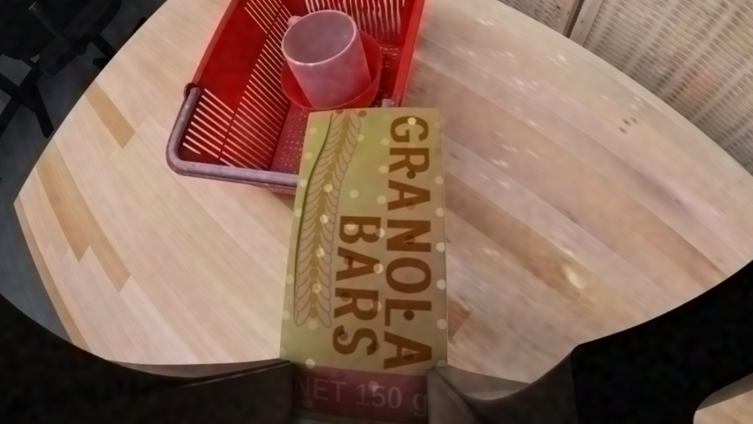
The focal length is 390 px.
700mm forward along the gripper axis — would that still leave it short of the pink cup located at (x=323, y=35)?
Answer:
No
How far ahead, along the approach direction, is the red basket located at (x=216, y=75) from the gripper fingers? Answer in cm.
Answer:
The axial distance from the jaws to the red basket located at (x=216, y=75) is 27.7cm.
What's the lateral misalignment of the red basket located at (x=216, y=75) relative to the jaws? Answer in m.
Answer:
The left-right offset of the red basket located at (x=216, y=75) with respect to the end effector is 0.173m to the left.
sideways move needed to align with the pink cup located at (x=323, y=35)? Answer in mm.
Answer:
Compared with the fingertips, the pink cup located at (x=323, y=35) sits off to the side by 81mm to the left.
